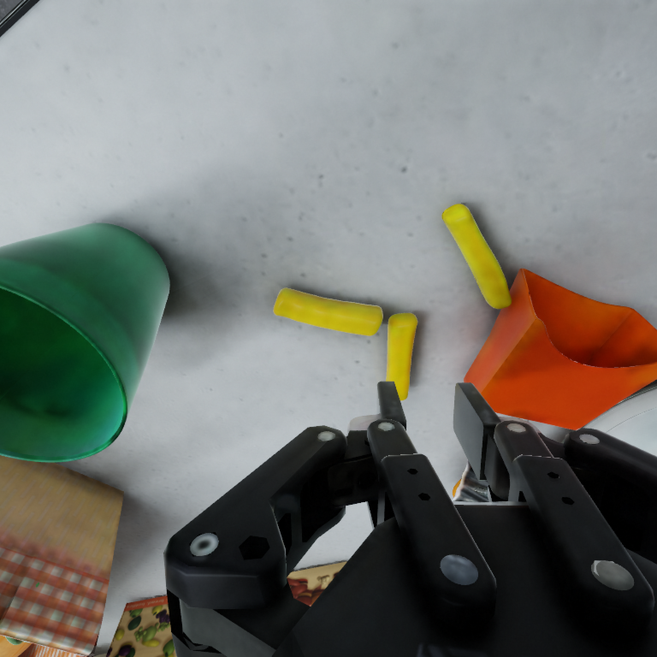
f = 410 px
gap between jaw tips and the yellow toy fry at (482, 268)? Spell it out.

Sixty-eight millimetres.

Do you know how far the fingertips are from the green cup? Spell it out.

One hundred seventy-one millimetres.

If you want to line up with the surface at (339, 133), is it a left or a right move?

Left.

